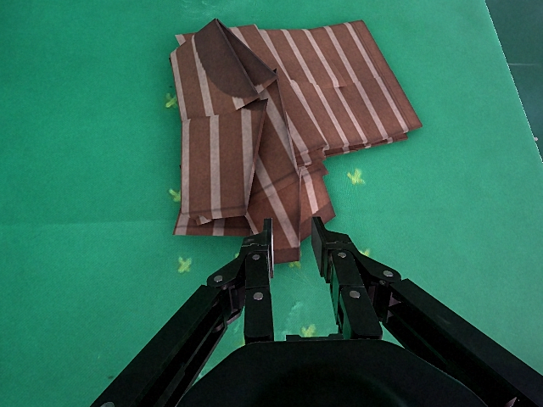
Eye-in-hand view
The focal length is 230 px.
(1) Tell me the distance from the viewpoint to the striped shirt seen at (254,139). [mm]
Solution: approx. 163 millimeters
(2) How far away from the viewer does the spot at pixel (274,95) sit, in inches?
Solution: approx. 6.6 inches
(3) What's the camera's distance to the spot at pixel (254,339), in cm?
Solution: approx. 7.5 centimeters
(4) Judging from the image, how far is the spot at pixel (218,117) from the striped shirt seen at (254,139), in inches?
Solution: approx. 1.5 inches
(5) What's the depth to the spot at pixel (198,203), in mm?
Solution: approx. 169 millimeters
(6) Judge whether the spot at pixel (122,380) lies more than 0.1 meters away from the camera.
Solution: no
